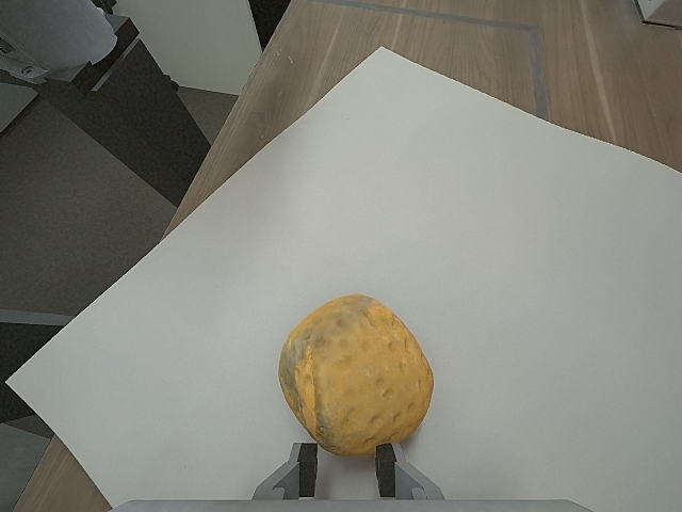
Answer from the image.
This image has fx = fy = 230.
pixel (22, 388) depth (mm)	213
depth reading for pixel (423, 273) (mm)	256
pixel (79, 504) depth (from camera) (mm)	198
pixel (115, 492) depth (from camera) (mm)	190
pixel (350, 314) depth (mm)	169
